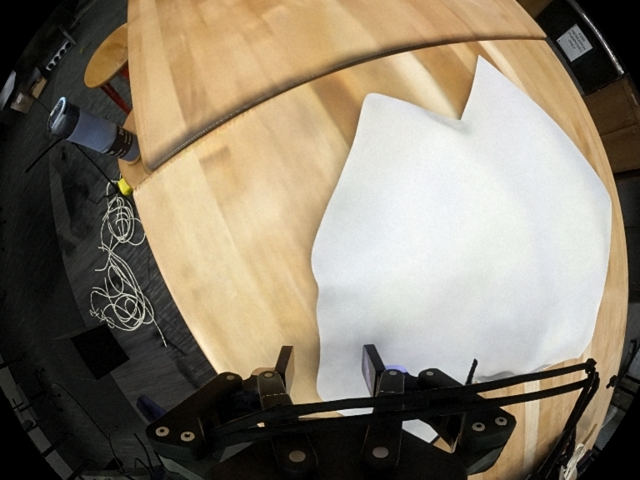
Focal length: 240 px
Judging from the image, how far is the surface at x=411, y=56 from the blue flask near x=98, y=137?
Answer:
Approx. 22 in.
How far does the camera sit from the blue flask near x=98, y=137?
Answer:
Approx. 13 in.
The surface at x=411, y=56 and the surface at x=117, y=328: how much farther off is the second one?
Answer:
Approx. 40 in.
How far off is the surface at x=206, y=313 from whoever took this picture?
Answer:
Approx. 7 in.
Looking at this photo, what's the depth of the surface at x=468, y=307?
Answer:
Approx. 6 in.
